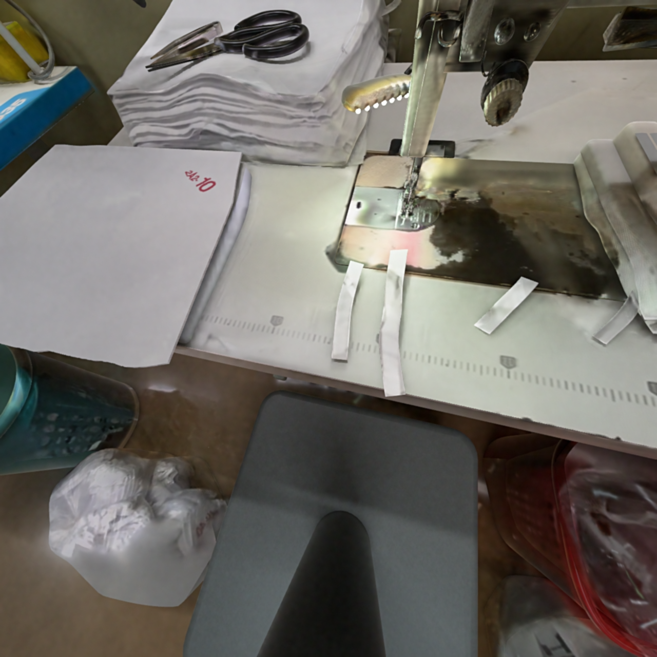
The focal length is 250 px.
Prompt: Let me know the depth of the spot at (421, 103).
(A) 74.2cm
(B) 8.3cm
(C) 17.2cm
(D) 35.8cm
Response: (C)

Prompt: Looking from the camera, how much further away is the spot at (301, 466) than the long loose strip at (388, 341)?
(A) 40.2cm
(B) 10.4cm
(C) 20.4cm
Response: (A)

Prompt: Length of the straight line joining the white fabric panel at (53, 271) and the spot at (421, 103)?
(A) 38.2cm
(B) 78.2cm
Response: (A)

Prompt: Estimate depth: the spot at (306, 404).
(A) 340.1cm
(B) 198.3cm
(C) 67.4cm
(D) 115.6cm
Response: (C)

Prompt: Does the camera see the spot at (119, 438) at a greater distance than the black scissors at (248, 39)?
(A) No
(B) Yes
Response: (B)

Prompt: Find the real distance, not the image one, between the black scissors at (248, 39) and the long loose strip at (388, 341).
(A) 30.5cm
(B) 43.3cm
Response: (B)

